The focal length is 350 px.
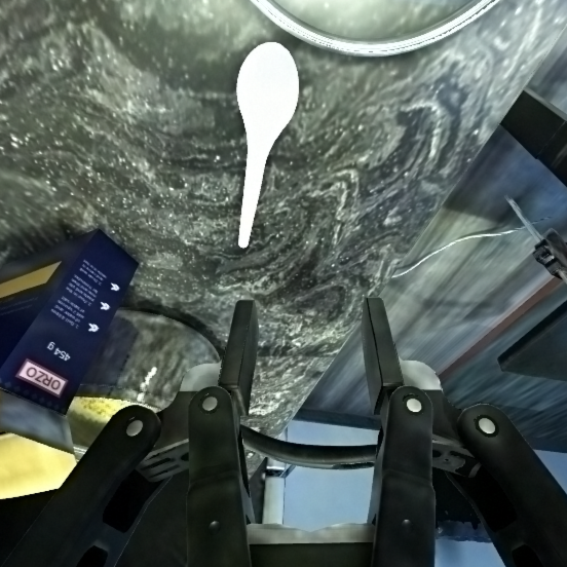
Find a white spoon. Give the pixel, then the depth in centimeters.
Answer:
(256, 87), 19.0 centimeters

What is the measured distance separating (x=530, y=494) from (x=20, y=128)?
298 mm

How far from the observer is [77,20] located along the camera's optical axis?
0.176 meters

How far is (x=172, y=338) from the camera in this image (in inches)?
12.84

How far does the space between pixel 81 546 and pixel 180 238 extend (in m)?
0.221

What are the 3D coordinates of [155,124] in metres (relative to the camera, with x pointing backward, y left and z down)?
(-0.213, 0.077, -0.098)

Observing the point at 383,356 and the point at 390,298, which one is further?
the point at 390,298

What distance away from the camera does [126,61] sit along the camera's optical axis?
0.616 feet

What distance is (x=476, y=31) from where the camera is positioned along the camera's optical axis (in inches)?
6.44

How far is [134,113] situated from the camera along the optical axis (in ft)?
0.686

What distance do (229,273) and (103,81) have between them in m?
0.162

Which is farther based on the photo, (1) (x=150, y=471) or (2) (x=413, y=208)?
(2) (x=413, y=208)

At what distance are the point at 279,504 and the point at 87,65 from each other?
4.689ft

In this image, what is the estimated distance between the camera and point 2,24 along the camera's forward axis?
0.590 feet

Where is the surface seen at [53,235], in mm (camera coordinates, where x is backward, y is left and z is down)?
(-286, 178, -39)

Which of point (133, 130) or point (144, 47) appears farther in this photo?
point (133, 130)

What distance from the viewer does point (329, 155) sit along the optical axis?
22.0 centimetres

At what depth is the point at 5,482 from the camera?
9.49 inches
